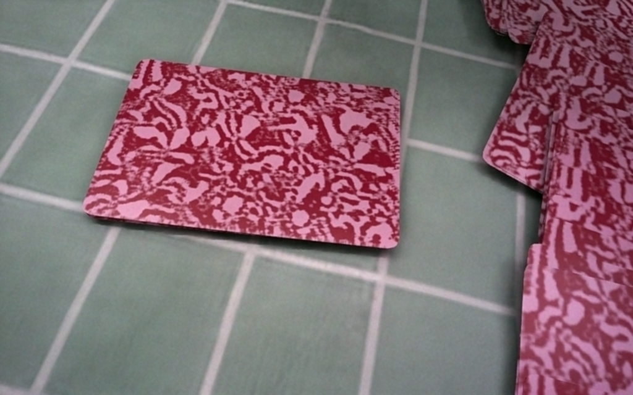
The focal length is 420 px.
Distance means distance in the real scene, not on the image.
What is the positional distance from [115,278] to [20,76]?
0.077 metres

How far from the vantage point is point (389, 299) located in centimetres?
11.4

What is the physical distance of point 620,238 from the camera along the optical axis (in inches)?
4.67

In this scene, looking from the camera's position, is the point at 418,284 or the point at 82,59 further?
the point at 82,59

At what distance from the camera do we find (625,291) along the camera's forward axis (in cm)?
11.1

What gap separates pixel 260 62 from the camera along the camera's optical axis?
5.87 inches

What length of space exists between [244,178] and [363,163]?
0.036 meters

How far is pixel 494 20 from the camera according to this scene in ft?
0.515

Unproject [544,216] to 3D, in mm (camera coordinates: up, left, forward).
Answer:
(-6, -66, 121)

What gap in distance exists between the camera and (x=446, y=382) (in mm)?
105

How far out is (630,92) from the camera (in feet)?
0.470

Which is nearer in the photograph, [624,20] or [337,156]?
[337,156]

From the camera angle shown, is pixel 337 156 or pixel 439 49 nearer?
pixel 337 156

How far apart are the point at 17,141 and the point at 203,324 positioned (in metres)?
0.080

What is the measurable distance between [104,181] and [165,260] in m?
0.029

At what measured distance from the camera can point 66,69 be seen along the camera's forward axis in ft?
0.453

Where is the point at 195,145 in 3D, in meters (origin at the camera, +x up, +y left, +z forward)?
(0.015, 0.036, 0.126)

